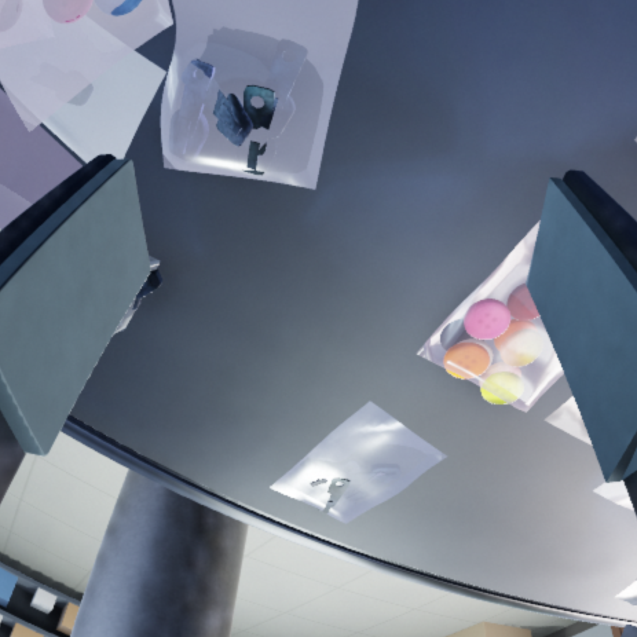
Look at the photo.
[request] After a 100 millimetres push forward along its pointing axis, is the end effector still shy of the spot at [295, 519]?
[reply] no
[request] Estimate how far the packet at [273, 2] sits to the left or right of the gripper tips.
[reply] 1.8 centimetres left
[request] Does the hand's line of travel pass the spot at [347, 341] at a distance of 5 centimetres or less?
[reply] no
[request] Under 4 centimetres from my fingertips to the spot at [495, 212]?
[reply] no
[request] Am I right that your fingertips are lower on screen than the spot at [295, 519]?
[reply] no
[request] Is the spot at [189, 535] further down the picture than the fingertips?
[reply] yes
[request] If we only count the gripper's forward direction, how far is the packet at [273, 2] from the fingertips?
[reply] 5.7 centimetres
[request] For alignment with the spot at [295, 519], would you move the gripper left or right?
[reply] left
